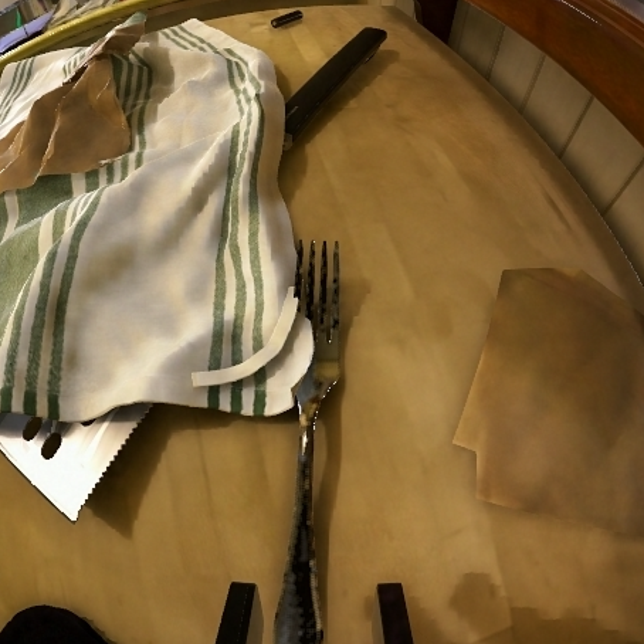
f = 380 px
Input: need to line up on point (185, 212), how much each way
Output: 7.6cm left / 11.7cm up
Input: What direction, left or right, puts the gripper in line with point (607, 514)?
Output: right
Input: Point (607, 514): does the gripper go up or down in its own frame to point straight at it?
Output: down
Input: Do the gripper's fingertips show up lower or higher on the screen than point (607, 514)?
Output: lower
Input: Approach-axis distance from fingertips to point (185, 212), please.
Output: 13.9cm
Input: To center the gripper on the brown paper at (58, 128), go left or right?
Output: left
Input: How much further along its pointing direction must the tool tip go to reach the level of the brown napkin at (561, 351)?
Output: 10.7cm
